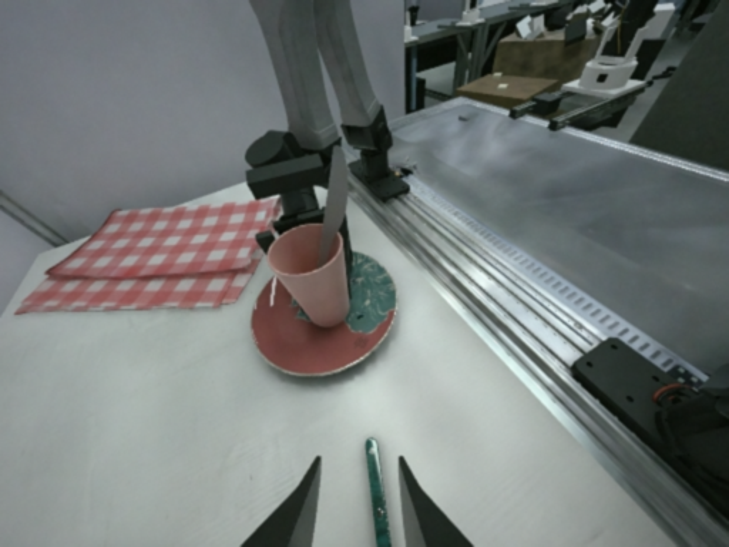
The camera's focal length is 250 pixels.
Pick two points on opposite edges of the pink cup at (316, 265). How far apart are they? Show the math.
Physical span ≈ 12.7 cm
Endpoints: (288, 230), (348, 305)
Span in pixels = √((348 - 288)² + (305 - 230)²) = 96 px
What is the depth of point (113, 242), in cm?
57.9
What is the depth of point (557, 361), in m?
0.30
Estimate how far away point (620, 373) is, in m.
0.27
